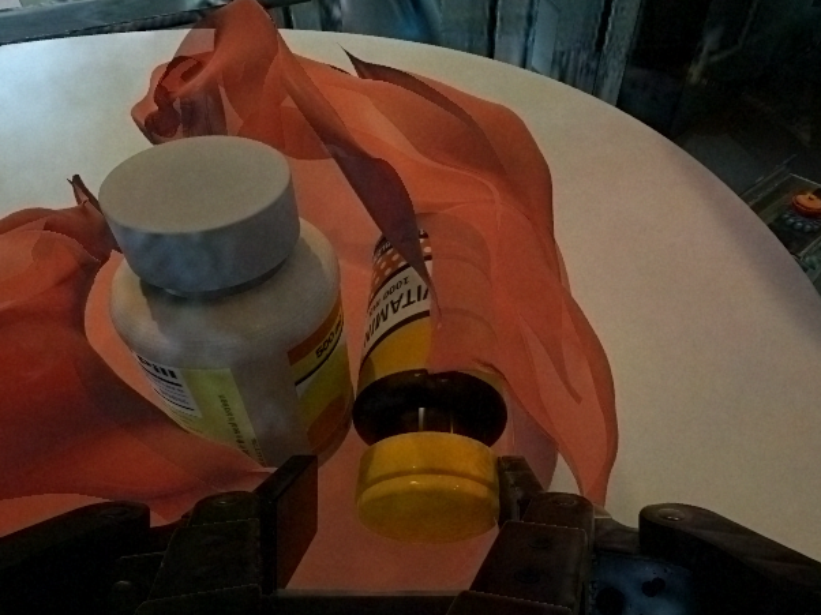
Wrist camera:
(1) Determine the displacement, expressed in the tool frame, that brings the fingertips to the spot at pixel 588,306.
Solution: right 3.2 inches, up 2.1 inches, forward 4.1 inches
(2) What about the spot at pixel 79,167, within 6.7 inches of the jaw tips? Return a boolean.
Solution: false
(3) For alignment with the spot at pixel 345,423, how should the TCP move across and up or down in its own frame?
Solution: left 0.9 inches, up 0.5 inches
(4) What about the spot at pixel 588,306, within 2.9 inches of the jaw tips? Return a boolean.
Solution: false
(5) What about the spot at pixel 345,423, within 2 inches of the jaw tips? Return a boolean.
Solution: true
